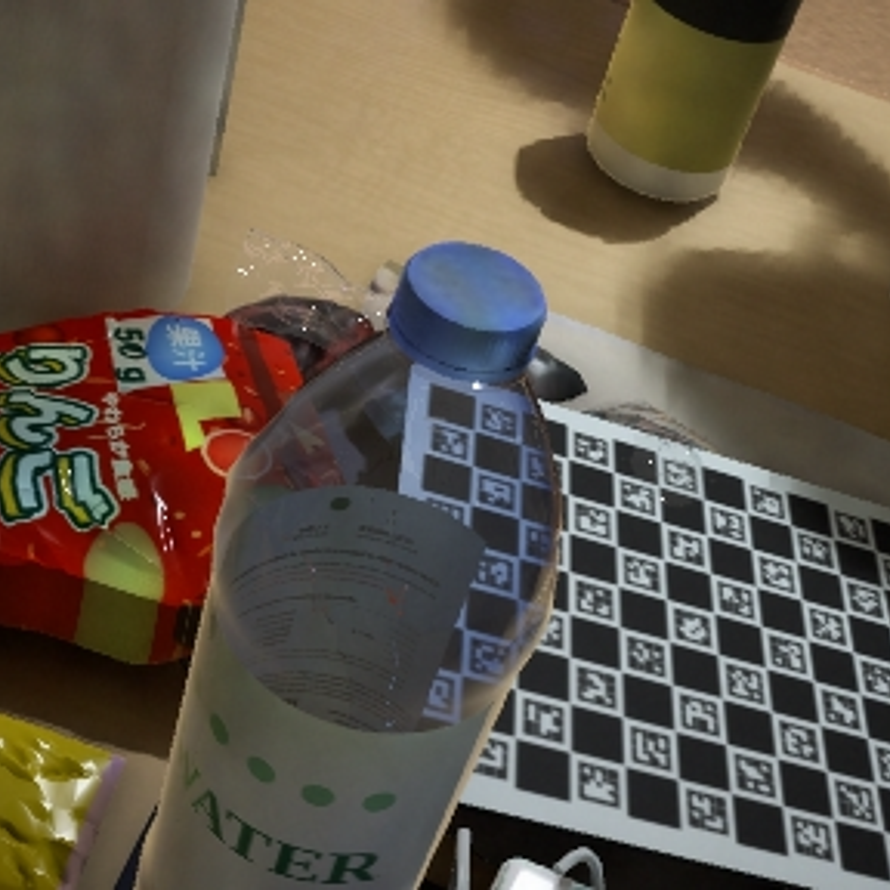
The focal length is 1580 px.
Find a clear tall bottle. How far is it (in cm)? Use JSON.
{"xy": [329, 520], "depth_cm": 33.0}
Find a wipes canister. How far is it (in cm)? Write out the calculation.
Position in the image: (690, 131)
Endpoints: (615, 52), (754, 111)
Span in pixels = √((754 − 615)² + (111 − 52)²) = 151 px
True span ≈ 8.1 cm
Depth = focal length × true span / span in pixels = 1580 × 8.1 / 151 = 84.8 cm
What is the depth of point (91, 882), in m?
0.493
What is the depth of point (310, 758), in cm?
36.6
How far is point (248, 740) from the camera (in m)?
0.372
